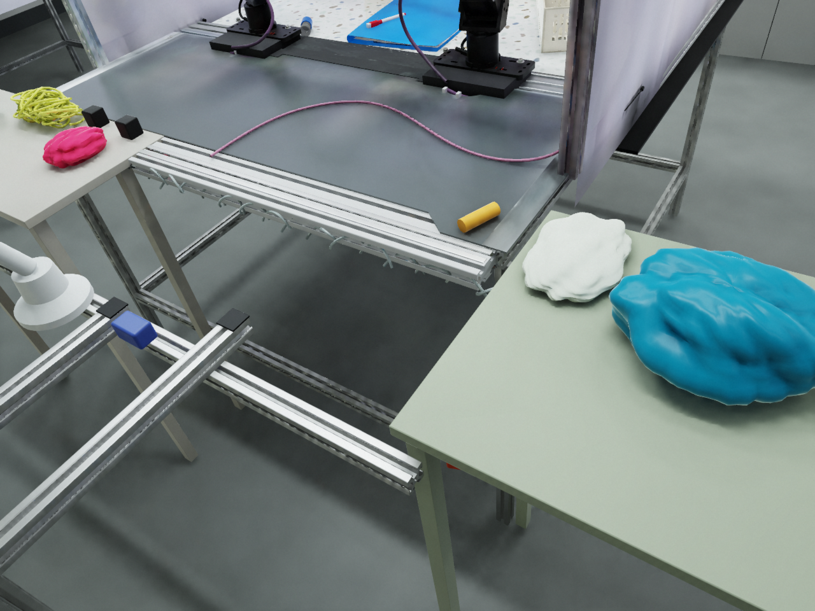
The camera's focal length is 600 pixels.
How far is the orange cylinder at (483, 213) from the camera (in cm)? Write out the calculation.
True span ~ 6.5 cm
Endpoints: (458, 227), (499, 206)
Span in pixels = sqrt((499 - 458)**2 + (227 - 206)**2) = 46 px
Distance from the camera = focal length * true span / span in pixels = 600 * 6.5 / 46 = 84.8 cm
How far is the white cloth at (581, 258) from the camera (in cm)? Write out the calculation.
True span ~ 11.4 cm
Endpoints: (532, 248), (623, 268)
Span in pixels = sqrt((623 - 532)**2 + (268 - 248)**2) = 93 px
Distance from the camera = focal length * true span / span in pixels = 600 * 11.4 / 93 = 73.5 cm
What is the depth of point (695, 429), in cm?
58.5
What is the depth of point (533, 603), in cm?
122.2
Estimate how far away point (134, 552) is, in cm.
139.5
